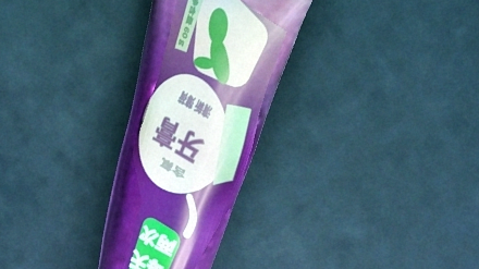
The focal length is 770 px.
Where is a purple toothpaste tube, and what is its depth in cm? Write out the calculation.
Pixel: (250, 25)
Edges: (131, 109), (253, 155)
Apparent size = sqrt((253 - 131)**2 + (155 - 109)**2) = 130 px
Actual size ~ 4.2 cm
Depth = focal length * actual size / apparent size = 770 * 4.2 / 130 = 24.9 cm
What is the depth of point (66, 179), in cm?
27.8
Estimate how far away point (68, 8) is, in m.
0.255
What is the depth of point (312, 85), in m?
0.256
